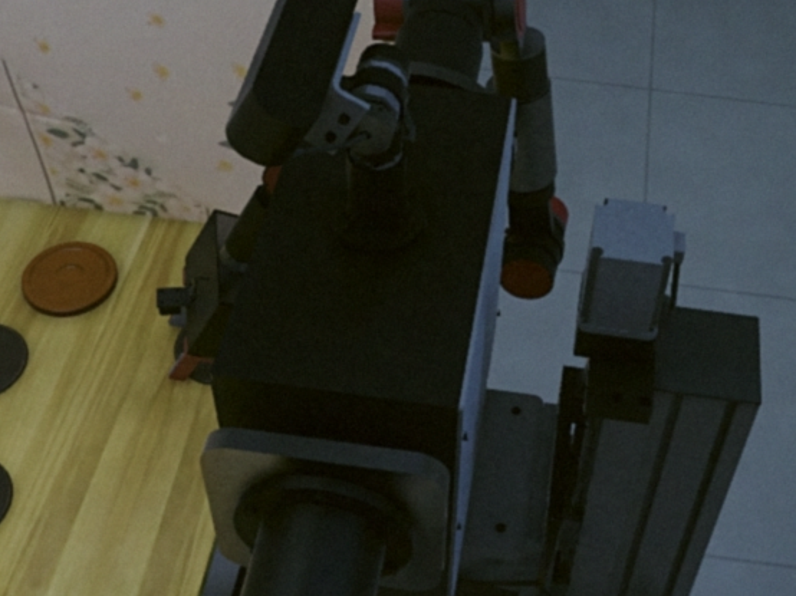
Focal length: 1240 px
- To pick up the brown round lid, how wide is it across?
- 0.11 m wide.
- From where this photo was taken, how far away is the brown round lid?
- 1.50 m or so.
